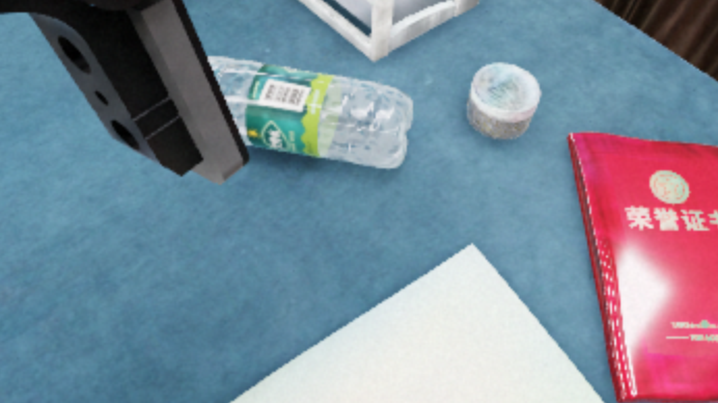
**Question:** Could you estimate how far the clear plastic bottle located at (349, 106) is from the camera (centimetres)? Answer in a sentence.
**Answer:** That's 38 centimetres.

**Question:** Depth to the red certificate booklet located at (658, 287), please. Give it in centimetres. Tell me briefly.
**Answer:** Around 35 centimetres.

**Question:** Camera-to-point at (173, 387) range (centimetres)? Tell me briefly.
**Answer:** Depth: 34 centimetres.

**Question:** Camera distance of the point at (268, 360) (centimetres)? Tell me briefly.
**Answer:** Looks like 35 centimetres.

